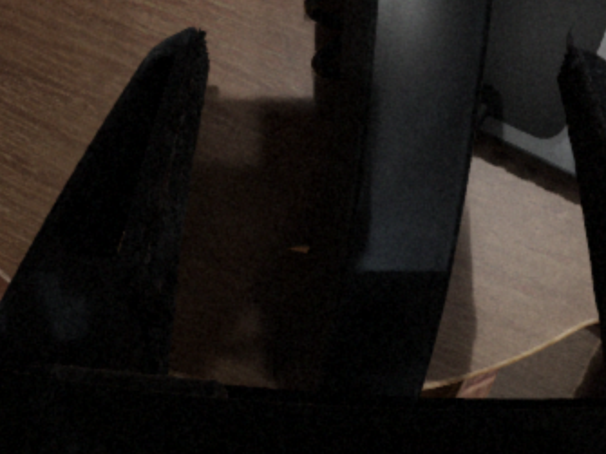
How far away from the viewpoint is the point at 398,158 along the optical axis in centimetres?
14.3

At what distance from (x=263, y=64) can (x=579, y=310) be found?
133 millimetres

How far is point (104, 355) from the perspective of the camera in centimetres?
7.1

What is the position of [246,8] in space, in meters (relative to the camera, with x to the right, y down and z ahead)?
(-0.018, -0.070, 0.203)

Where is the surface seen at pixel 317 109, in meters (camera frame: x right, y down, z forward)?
(0.004, -0.037, 0.206)

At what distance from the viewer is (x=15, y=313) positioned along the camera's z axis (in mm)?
74

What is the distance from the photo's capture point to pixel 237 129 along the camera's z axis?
20.8 cm

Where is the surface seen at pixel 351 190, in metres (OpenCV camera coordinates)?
(0.011, -0.008, 0.146)

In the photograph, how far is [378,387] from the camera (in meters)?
0.175

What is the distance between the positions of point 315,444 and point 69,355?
0.104 ft

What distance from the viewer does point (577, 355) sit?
0.794 metres

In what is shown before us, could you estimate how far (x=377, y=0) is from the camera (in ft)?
0.429

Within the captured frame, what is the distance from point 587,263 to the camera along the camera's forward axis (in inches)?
8.17

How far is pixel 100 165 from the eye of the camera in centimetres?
9.4

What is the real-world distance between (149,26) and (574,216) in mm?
153
